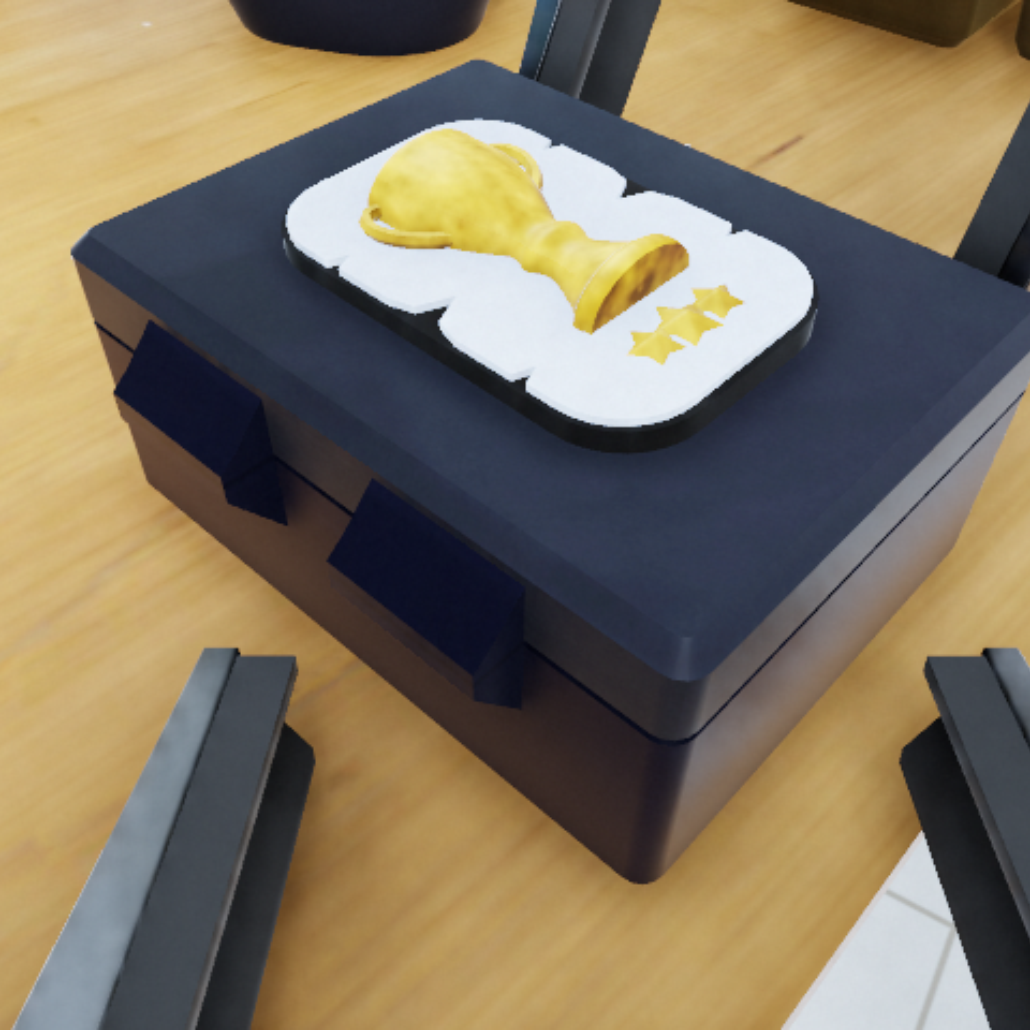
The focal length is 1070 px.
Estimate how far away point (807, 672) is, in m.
0.15
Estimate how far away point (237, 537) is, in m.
0.18
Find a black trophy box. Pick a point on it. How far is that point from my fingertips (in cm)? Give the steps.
Where the fingertips would meet: pixel (605, 643), depth ≈ 15.5 cm
Black trophy box: pixel (471, 333), depth ≈ 13.8 cm
Ahead = object depth - fingertip depth = 13.8 - 15.5 = -1.7 cm
Right of the fingertips ≈ -1.8 cm
Down from the fingertips ≈ -4.2 cm
Total distance = √(ahead² + right² + down²) = √((-1.7)² + (-1.8)² + (-4.2)²) = 4.9 cm
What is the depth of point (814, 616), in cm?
13.4
